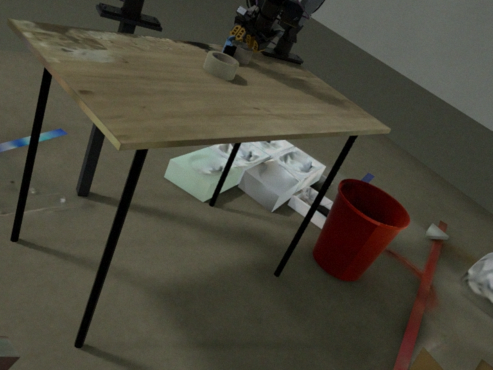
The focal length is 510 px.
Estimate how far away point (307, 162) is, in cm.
294.2
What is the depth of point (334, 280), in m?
2.221
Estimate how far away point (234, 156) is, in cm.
219.9
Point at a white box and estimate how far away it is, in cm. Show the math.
Position in the image: (265, 189)
Opposite edges: (249, 168), (288, 199)
Size in the image = sqrt((288 - 249)^2 + (199 - 168)^2) = 50 px
True size ≈ 26.2 cm
Distance = focal length * true size / size in the image = 510 * 26.2 / 50 = 267.2 cm
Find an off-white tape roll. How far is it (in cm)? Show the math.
Position in the image: (216, 67)
Opposite edges: (205, 59), (236, 71)
Size in the image = sqrt((236 - 205)^2 + (71 - 59)^2) = 33 px
True size ≈ 10.0 cm
Distance = focal length * true size / size in the image = 510 * 10.0 / 33 = 154.5 cm
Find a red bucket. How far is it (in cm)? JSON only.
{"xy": [346, 230], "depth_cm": 211.7}
